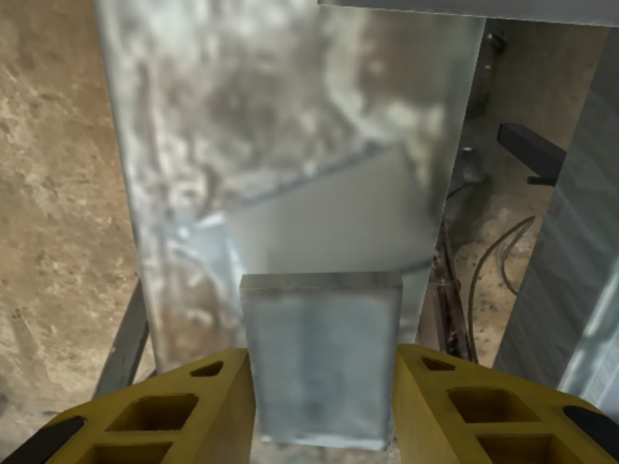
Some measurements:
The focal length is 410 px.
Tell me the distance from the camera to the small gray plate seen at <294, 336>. ~8.4 cm
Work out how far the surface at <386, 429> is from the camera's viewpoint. ~9.8 cm
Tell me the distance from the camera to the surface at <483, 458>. ~5.2 cm
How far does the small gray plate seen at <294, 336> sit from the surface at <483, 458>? ~4.2 cm
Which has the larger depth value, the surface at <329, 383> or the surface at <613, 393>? the surface at <613, 393>
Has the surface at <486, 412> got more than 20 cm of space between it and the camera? no
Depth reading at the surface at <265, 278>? ~8.1 cm
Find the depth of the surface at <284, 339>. ~8.5 cm
